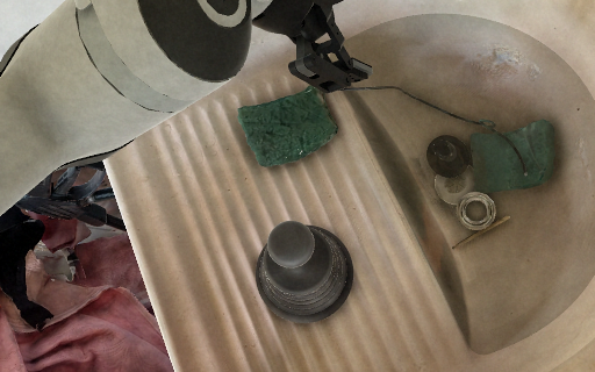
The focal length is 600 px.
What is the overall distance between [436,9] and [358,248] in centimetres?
29.8

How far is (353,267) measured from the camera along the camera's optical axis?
0.680m

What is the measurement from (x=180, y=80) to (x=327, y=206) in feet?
1.269

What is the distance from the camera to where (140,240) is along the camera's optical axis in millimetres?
702

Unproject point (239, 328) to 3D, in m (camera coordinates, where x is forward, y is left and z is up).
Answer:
(0.675, 0.064, -0.159)

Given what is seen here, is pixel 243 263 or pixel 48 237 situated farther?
pixel 48 237

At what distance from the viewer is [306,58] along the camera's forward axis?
1.642 feet

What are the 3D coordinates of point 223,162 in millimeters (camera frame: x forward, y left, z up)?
(729, 89, 29)

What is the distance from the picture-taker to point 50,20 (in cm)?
36.9

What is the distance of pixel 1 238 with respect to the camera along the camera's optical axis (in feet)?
2.751

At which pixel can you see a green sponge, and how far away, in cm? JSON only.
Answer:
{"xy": [299, 123], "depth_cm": 71.5}

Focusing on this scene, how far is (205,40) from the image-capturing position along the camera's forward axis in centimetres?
33.2

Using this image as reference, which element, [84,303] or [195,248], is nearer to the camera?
[195,248]

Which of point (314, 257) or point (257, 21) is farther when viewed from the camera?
point (314, 257)

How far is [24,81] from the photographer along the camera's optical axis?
1.223 ft

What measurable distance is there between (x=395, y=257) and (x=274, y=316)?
5.95 inches

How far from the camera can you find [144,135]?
74.8 centimetres

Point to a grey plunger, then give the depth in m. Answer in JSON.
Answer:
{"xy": [303, 290], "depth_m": 0.588}

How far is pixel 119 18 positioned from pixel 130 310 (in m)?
0.694
